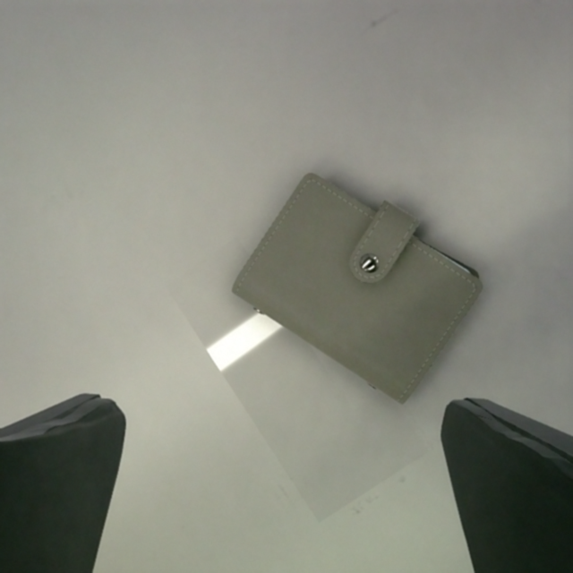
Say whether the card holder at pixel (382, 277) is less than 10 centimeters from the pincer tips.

no

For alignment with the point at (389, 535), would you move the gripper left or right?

Right, no doubt.

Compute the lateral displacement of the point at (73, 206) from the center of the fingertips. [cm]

I'd say 12.1 centimeters left.

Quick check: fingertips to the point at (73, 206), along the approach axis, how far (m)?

0.225 meters more.

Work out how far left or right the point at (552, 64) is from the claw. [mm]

It's 141 millimeters right.

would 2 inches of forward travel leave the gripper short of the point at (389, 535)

yes

